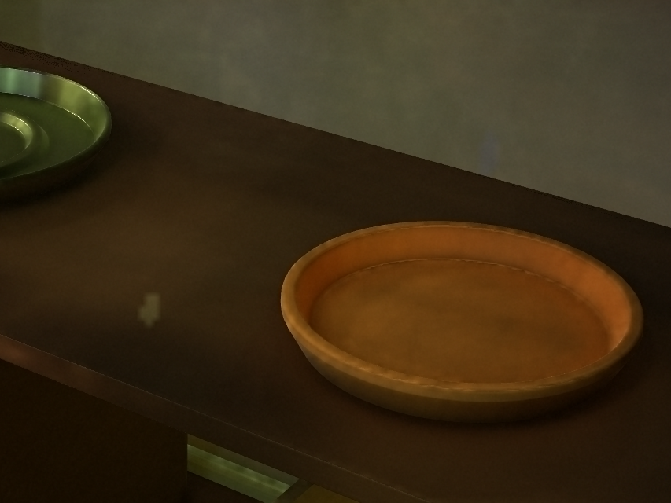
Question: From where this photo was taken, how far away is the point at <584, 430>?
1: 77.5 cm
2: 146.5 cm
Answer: 1

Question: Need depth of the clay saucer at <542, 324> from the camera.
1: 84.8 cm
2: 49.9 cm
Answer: 1

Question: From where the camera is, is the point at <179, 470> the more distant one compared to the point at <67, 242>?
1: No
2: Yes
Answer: 2

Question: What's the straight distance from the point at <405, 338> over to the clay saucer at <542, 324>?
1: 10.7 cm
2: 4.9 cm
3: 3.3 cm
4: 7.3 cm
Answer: 4

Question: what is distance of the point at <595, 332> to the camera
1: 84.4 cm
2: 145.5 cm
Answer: 1

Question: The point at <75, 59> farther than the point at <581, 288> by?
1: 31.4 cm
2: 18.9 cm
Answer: 1

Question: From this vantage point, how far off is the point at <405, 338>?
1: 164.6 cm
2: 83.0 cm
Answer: 2

